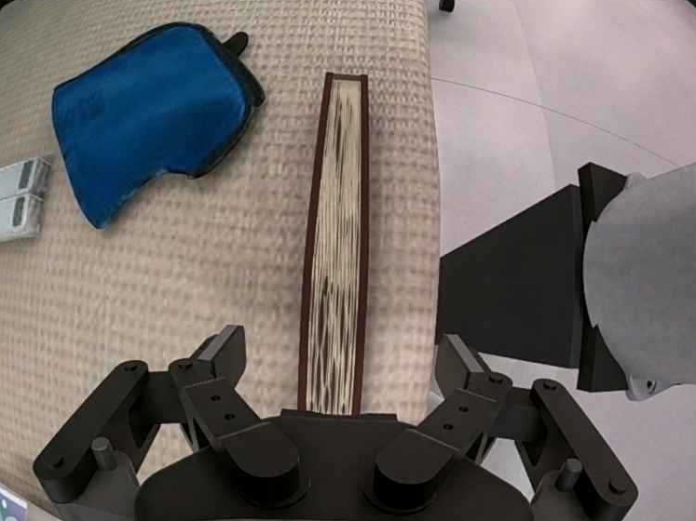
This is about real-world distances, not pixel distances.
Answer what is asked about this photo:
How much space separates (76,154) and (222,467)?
23.7 centimetres

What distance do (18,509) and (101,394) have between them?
8.60 inches

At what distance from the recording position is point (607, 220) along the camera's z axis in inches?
7.85

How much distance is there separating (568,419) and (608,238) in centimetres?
17.3

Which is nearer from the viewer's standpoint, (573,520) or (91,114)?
(573,520)

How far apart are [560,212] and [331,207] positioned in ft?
0.618

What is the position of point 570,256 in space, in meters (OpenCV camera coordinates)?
(0.167, -0.006, 0.224)

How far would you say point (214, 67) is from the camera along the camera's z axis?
0.203 m

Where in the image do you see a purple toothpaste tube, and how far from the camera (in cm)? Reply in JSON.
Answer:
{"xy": [20, 508], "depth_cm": 12.0}

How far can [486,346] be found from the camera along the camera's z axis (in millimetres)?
346

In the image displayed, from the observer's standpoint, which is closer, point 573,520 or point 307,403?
point 573,520

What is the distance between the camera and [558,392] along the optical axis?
3.59 inches

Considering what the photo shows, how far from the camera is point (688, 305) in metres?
0.126

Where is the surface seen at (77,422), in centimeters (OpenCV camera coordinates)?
(-6.8, 4.0, 6.2)

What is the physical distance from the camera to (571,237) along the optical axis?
225 mm

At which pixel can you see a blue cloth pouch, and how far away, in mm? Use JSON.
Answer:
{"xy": [191, 78], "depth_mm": 194}

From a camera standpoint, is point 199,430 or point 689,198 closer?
point 199,430

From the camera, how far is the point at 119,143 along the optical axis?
0.603 feet

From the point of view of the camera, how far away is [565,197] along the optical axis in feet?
0.776
